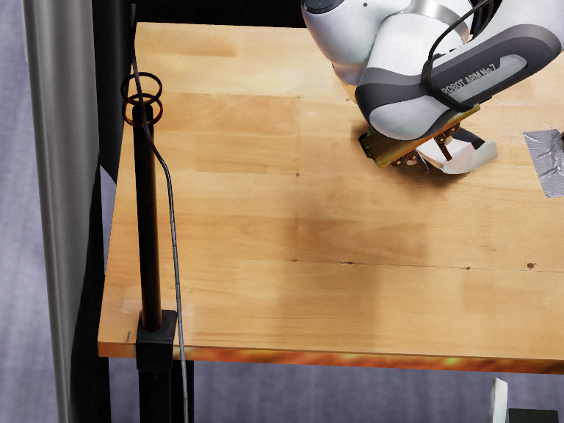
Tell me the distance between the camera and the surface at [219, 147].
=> Depth: 2.52 m.
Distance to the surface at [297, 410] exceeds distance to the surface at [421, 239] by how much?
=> It's 0.91 m deeper.
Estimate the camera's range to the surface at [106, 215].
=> Roughly 3.64 m.
